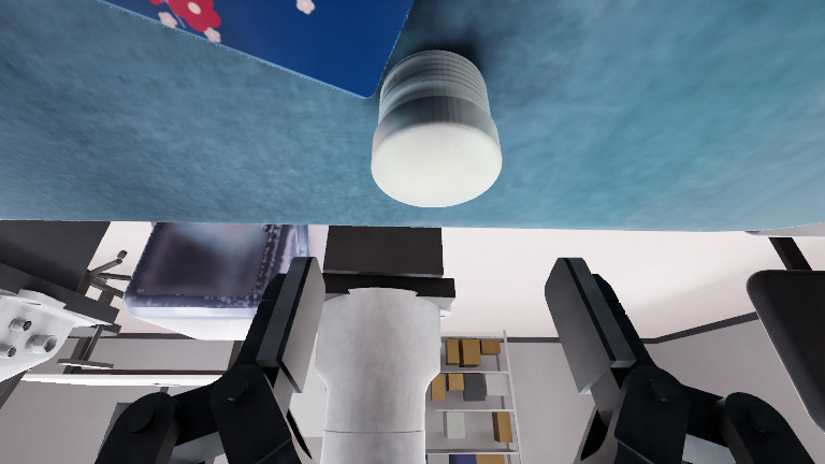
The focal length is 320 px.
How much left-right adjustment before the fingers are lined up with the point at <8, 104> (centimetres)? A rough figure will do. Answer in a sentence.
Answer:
The side-to-side move that centers the gripper on the point at <8, 104> is 21 cm to the left.
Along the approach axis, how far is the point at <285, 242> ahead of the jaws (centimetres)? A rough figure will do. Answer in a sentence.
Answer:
The fingertips would draw even with the point at <285, 242> after a forward move of 26 cm.
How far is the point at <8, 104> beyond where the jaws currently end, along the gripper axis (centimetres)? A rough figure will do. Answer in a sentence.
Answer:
The approach depth from the fingertips to the point at <8, 104> is about 8 cm.
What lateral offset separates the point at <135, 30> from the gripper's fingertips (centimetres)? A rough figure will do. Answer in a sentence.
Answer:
Centering the tool tip on the point at <135, 30> calls for a sideways translation of 12 cm to the left.
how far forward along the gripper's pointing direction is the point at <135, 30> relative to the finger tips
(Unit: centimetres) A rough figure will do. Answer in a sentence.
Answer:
The approach depth from the fingertips to the point at <135, 30> is about 7 cm.
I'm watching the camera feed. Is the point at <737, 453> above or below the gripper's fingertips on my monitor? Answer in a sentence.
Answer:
The point at <737, 453> appears below the gripper's fingertips in the 2D image.
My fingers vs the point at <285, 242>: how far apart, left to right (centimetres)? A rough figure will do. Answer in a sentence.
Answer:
For the fingers to line up with the point at <285, 242>, the hand should shift 20 cm to the left.
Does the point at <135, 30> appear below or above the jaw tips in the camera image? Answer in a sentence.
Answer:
The point at <135, 30> appears above the jaw tips in the camera image.
